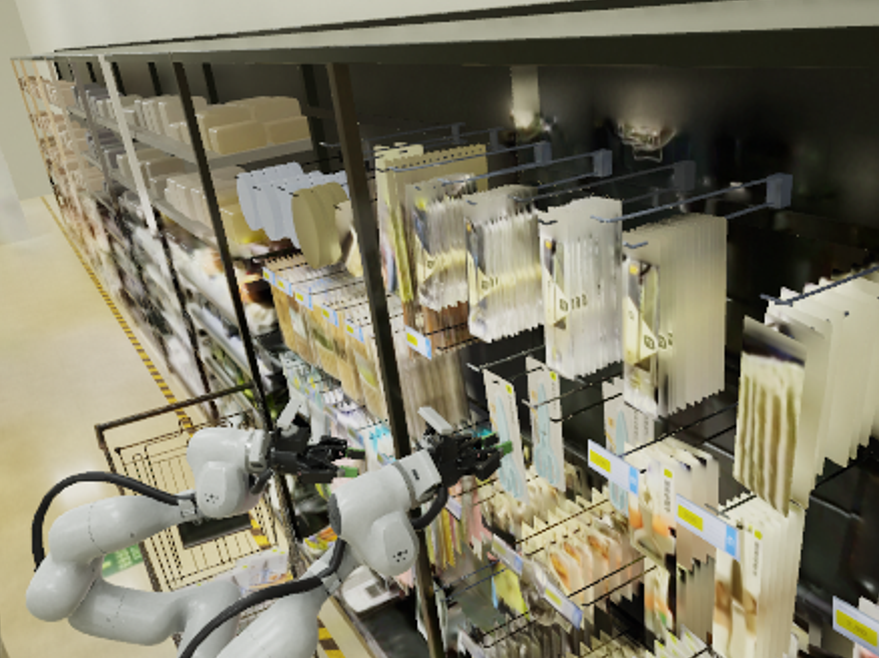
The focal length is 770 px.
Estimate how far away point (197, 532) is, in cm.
244.8
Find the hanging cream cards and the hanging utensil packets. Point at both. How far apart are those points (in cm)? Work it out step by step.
Hanging cream cards: at (781, 446), depth: about 81.1 cm
Hanging utensil packets: at (679, 321), depth: about 105.5 cm
Gap across the image: about 14.4 cm
Depth gap = 105.5 - 81.1 = 24.4 cm
Distance = sqrt(gap across the image^2 + depth gap^2) = sqrt(14.4^2 + 24.4^2) = 28.3 cm
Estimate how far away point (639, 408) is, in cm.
111.0
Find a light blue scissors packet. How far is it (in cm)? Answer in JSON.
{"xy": [508, 480], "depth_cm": 149.6}
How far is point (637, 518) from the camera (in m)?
1.176
